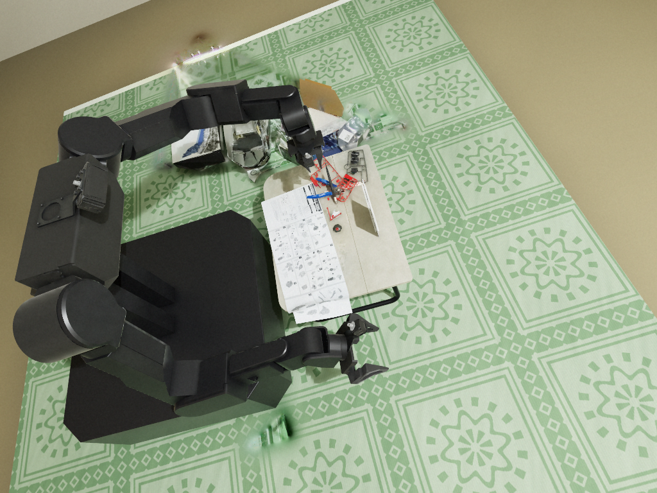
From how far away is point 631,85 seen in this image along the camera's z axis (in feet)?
4.840

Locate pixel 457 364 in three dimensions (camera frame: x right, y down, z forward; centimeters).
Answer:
(37.8, 34.4, 117.3)

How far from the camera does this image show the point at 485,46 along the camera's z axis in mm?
1737

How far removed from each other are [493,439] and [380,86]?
1417 mm

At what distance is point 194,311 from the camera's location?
118.0 centimetres

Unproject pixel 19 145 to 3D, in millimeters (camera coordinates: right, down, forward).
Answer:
(-1700, -556, 2209)

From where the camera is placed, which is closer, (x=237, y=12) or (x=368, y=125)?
(x=368, y=125)

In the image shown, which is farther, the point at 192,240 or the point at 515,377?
the point at 192,240

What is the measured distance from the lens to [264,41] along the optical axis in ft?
6.961

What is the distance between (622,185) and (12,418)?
224.6cm

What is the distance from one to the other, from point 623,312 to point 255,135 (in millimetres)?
1440

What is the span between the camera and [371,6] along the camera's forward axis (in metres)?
2.048

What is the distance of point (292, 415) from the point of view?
1215 mm

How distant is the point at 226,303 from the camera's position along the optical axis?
1.167 m

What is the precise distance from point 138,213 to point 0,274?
68.5 centimetres

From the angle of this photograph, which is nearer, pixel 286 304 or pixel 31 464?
pixel 286 304

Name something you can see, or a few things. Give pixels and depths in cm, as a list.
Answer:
- instruction manual (291, 230): 124.0 cm
- plastic bag (349, 141): 156.1 cm

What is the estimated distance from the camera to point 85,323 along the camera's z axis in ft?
2.164
